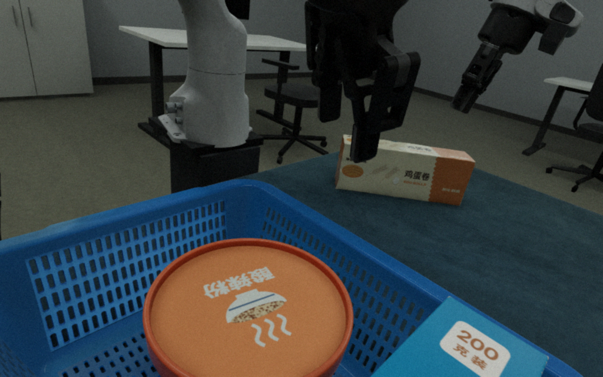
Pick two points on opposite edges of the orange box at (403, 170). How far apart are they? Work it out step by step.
Real size ≈ 23.2 cm
Opposite edges: (338, 161), (469, 179)
Size in the image = √((469 − 338)² + (179 − 161)²) = 132 px
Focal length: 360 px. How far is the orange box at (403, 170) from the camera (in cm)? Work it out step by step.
Depth = focal length × real size / size in the image = 360 × 23.2 / 132 = 63.3 cm
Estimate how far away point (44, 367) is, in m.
0.281
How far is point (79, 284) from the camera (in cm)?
29.5
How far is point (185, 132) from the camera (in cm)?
71.4
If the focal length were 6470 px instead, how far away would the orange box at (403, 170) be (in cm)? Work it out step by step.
Depth = focal length × real size / size in the image = 6470 × 23.2 / 132 = 1137.2 cm
